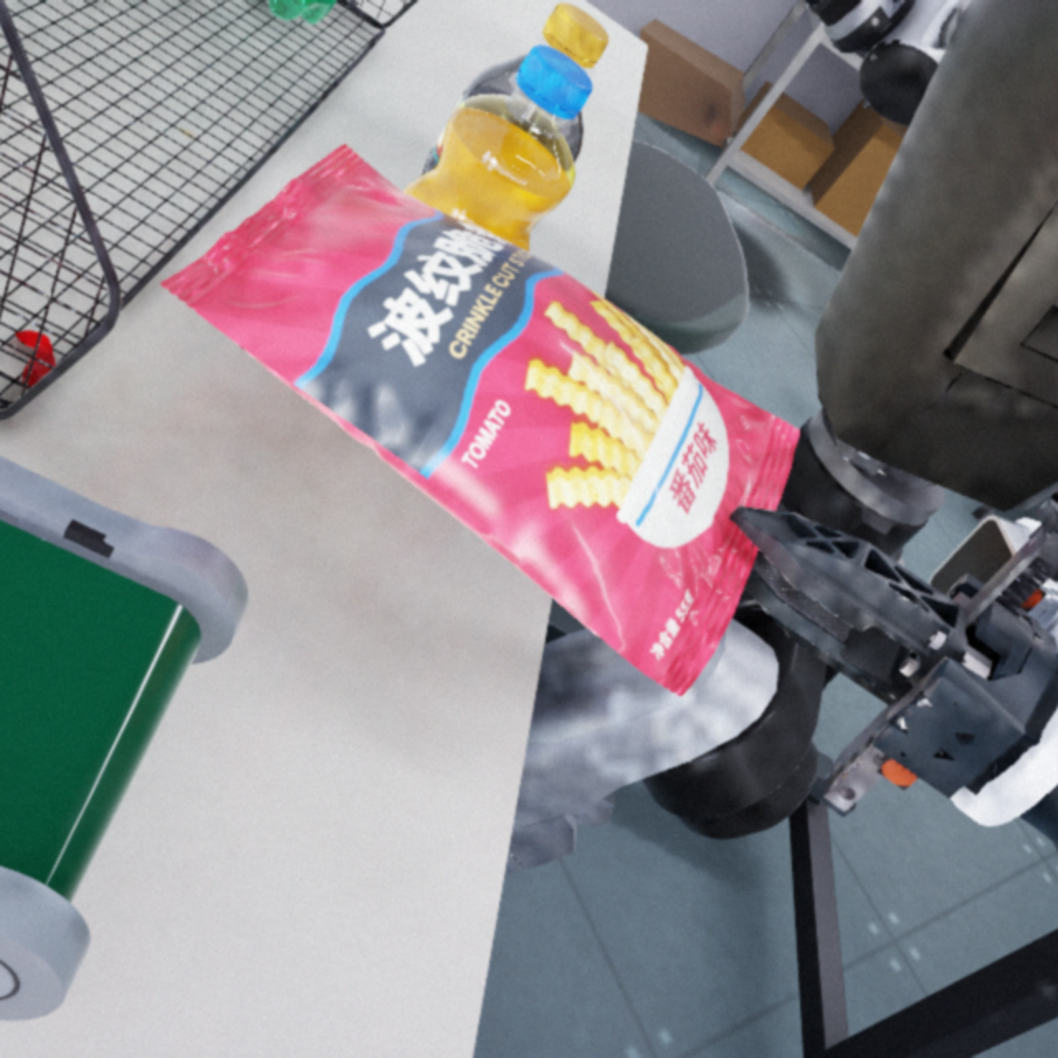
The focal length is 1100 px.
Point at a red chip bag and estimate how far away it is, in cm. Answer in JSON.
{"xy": [516, 442], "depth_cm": 30.2}
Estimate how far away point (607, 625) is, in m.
0.30
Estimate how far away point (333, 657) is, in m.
0.39
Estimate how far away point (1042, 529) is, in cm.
32.5
